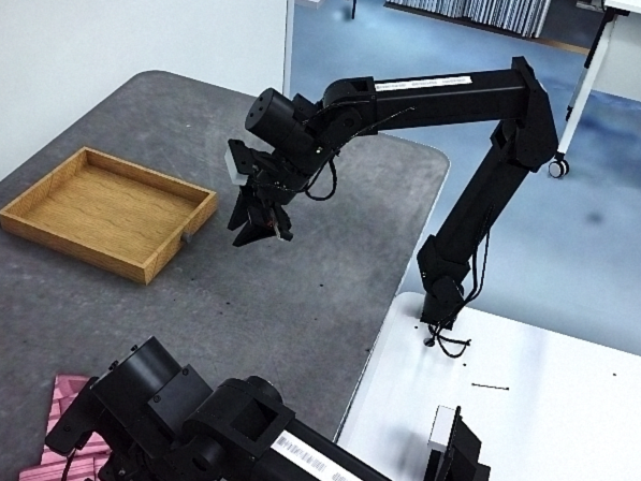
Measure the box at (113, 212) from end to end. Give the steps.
True span ≈ 30.7 cm
Edge pixels: (36, 183), (189, 242)
Span in the image = √((189 - 36)² + (242 - 183)²) = 164 px
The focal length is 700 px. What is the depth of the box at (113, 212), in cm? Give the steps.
Distance = focal length · true span / span in the image = 700 · 30.7 / 164 = 131.0 cm
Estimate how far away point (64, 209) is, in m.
1.26
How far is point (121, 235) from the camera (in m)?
1.23
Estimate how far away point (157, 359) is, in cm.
53.5
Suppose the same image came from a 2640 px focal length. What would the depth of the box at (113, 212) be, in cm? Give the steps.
Distance = focal length · true span / span in the image = 2640 · 30.7 / 164 = 494.2 cm
